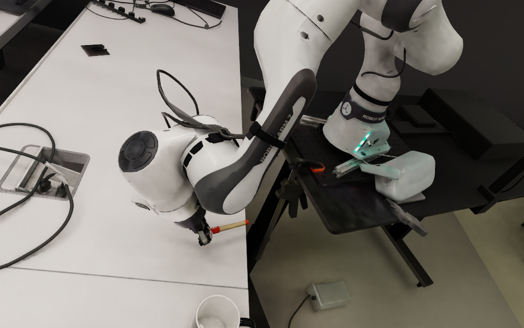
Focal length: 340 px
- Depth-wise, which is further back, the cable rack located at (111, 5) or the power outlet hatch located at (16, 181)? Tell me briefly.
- The cable rack is the more distant one.
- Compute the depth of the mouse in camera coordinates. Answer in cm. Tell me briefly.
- Depth: 163 cm.
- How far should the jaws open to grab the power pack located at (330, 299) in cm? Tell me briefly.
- The power pack located at (330, 299): about 11 cm.
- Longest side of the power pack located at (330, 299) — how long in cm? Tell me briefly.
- 19 cm.
